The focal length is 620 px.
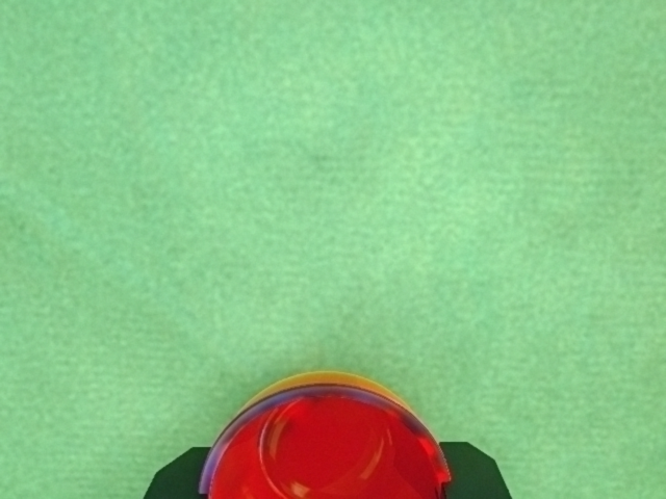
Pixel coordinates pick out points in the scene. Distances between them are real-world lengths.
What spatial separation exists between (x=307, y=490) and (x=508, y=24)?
4.45 inches

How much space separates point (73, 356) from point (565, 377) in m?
0.12

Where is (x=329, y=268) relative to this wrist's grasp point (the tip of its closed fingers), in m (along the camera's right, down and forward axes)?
(0.000, -0.042, 0.014)

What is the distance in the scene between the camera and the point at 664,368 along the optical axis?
147mm

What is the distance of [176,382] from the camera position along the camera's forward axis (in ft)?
0.48

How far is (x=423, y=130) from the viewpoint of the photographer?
140mm

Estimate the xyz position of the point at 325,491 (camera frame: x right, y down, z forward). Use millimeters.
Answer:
(-2, 55, 141)

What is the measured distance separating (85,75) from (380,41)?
6.6 cm

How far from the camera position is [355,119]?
0.14 meters

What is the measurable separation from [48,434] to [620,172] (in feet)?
0.48

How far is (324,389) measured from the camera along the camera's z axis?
0.11 metres

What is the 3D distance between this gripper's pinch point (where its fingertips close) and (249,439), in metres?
0.02

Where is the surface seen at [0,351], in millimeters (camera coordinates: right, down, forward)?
(-78, 24, 146)

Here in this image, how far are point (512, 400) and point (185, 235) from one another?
86 mm

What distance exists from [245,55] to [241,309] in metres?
0.06

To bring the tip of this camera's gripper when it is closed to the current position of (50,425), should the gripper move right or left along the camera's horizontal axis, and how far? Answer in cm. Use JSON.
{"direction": "left", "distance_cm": 6.6}

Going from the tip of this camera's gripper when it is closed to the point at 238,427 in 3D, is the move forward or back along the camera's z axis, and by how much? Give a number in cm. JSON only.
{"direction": "back", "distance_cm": 1.8}

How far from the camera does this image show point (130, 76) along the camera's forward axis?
0.454ft

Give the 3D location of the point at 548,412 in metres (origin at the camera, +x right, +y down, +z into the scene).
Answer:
(0.051, 0.039, 0.148)

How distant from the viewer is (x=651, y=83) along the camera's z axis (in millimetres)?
139

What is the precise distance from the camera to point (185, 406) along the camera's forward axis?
5.82 inches

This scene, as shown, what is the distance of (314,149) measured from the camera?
0.14 metres
